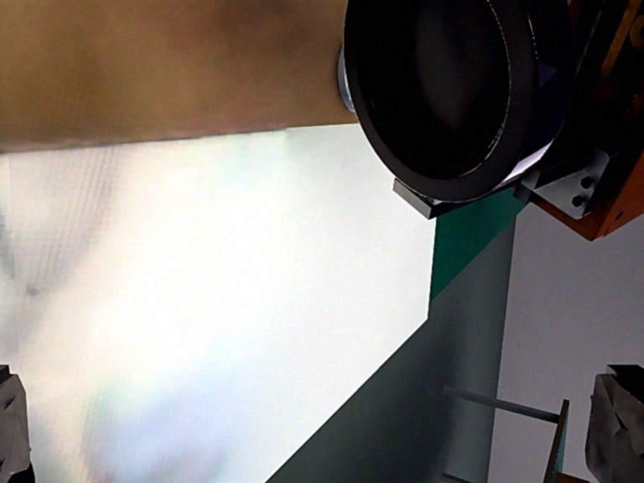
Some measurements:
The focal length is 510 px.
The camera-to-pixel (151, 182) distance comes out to 21.3 centimeters.
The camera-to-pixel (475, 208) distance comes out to 68.0 centimeters.
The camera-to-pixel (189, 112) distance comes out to 22.6 centimeters.
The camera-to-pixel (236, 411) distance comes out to 27.9 centimeters.
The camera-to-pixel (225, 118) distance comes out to 24.7 centimeters.
